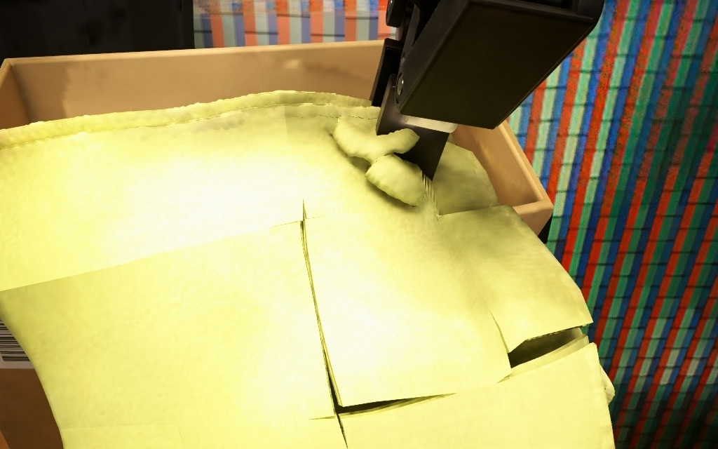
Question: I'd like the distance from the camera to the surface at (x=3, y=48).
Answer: It's 32.3 inches away.

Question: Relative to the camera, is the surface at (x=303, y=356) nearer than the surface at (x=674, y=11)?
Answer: yes

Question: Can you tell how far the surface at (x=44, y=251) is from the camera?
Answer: 8.1 inches or so.

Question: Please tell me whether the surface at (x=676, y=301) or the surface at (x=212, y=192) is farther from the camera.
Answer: The surface at (x=676, y=301) is further away.

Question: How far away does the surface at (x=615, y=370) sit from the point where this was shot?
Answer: Close to 48.3 inches.

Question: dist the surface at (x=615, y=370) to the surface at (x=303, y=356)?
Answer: The distance is about 44.9 inches.

